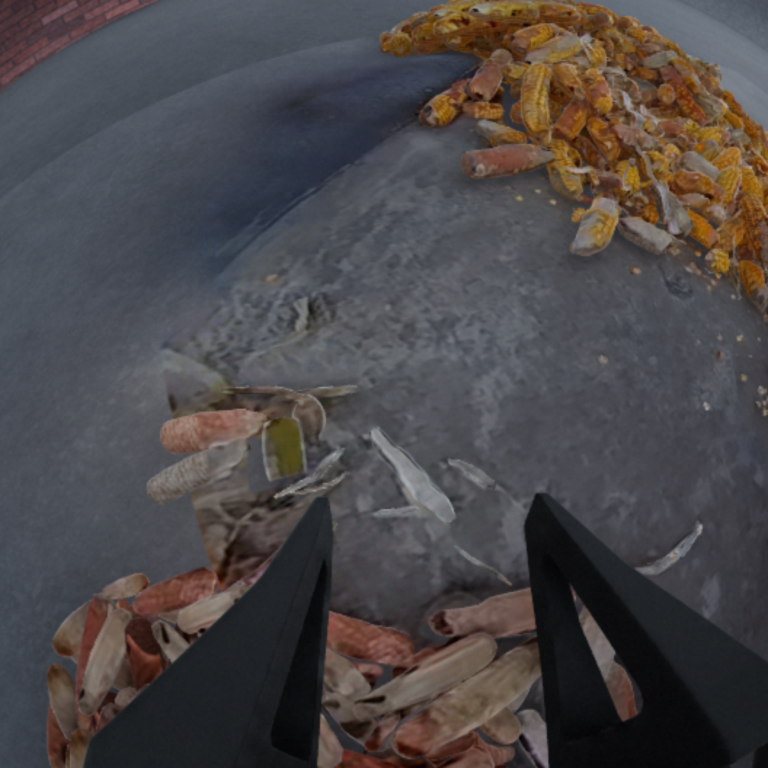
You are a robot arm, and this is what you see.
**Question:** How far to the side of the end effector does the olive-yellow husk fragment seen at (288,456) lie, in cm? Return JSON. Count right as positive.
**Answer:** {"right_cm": -7.4}

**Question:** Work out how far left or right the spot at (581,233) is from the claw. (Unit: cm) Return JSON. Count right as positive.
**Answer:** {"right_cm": 16.9}

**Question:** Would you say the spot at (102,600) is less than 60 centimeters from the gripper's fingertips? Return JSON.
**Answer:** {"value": true}

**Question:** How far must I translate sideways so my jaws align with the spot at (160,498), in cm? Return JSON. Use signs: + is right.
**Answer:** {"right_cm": -16.4}

